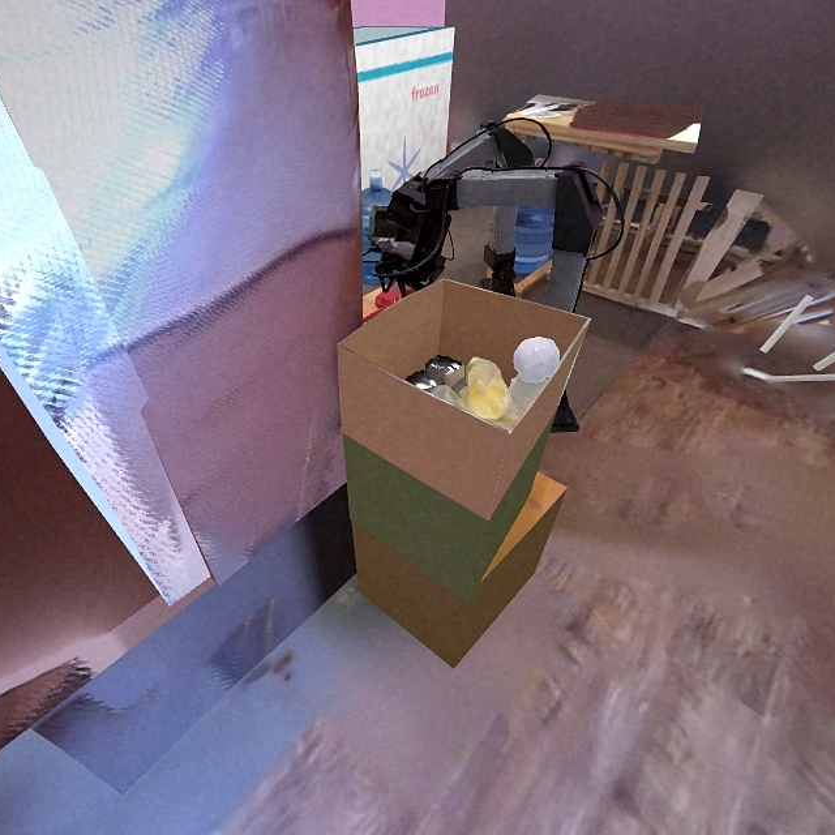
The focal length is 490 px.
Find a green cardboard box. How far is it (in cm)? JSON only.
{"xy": [437, 512], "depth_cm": 74.4}
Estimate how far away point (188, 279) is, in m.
0.508
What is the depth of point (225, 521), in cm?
72.5
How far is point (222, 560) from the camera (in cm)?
75.6
